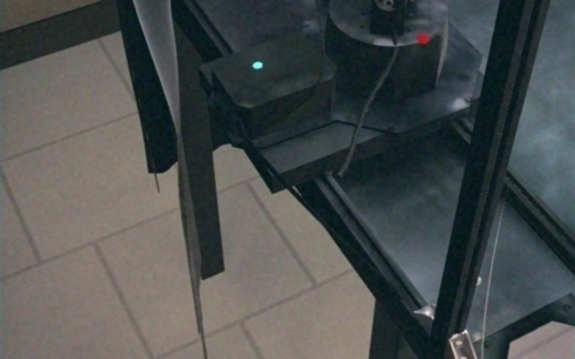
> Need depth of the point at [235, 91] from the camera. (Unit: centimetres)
Seen from the camera, the point at [235, 91] lies at a depth of 89.1 cm.
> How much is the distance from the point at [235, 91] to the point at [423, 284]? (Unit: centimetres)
As the crow flies, the point at [235, 91] to the point at [423, 284] is 26.2 cm.
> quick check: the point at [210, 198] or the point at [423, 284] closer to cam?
Between the point at [423, 284] and the point at [210, 198], the nearer to the camera turns out to be the point at [423, 284].
